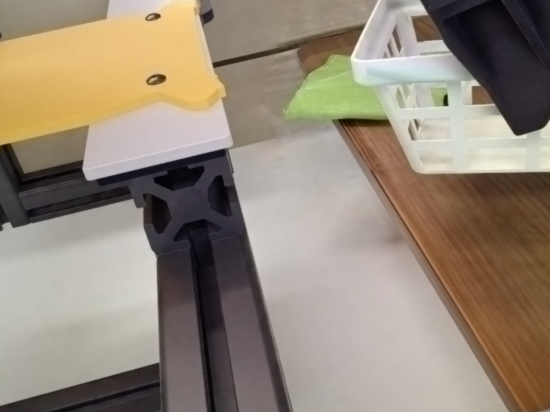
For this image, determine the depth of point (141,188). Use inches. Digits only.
10.4
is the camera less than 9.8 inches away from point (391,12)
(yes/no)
No
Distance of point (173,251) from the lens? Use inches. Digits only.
11.1
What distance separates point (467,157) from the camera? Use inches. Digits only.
12.0
